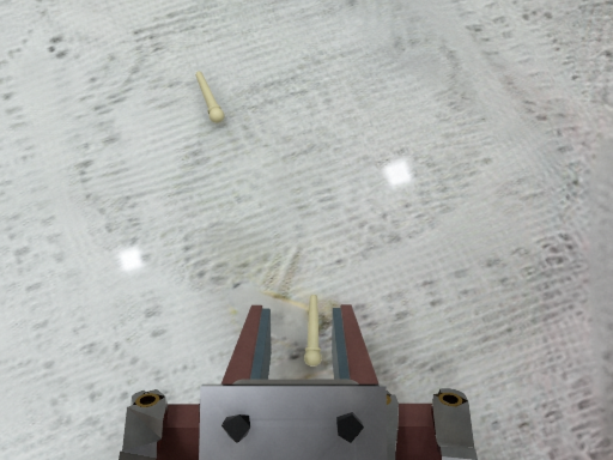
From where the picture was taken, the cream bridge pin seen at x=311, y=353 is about 23.3 cm away.
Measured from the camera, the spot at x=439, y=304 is 24.7 cm away.
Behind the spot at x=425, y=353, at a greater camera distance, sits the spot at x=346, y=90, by 3.7 cm.
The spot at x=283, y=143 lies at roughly 26.9 cm from the camera.
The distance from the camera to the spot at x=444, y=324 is 24.5 cm.
